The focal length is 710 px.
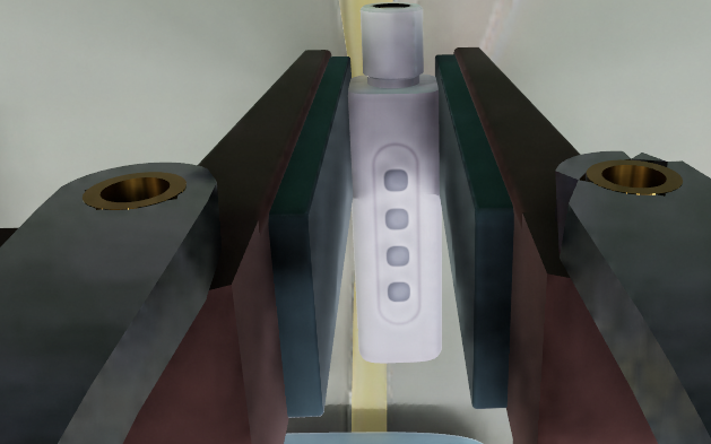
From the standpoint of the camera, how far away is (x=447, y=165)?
0.086 m

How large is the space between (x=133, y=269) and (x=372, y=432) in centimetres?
14.4

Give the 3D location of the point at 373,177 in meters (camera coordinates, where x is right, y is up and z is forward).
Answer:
(0.003, 0.007, 0.104)

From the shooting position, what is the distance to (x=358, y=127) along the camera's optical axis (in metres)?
0.101

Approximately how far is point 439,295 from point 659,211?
0.076m

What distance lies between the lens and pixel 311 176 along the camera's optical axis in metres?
0.062

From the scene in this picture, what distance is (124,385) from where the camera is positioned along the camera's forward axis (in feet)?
0.102

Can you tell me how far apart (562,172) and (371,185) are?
6.1 cm

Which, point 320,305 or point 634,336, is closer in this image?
point 634,336

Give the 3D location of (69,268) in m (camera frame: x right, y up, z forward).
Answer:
(-0.014, -0.002, 0.037)

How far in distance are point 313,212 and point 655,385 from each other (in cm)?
3.5

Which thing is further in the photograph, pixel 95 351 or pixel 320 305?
pixel 320 305

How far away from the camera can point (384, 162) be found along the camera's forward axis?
0.338 feet

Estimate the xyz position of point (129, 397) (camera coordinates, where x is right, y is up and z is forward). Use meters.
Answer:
(-0.009, -0.007, 0.032)

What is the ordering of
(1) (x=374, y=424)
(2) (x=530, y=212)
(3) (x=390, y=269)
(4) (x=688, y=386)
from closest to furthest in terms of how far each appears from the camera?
(4) (x=688, y=386), (2) (x=530, y=212), (3) (x=390, y=269), (1) (x=374, y=424)

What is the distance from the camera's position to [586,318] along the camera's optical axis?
0.042 m

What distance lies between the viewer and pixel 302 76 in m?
0.093

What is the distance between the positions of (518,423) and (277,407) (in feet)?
0.062

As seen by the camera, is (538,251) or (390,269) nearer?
(538,251)

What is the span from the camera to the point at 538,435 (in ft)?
0.156

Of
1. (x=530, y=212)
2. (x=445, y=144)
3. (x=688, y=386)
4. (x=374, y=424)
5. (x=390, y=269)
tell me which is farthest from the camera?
(x=374, y=424)

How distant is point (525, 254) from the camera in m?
0.050

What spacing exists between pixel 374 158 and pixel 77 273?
7.0 cm
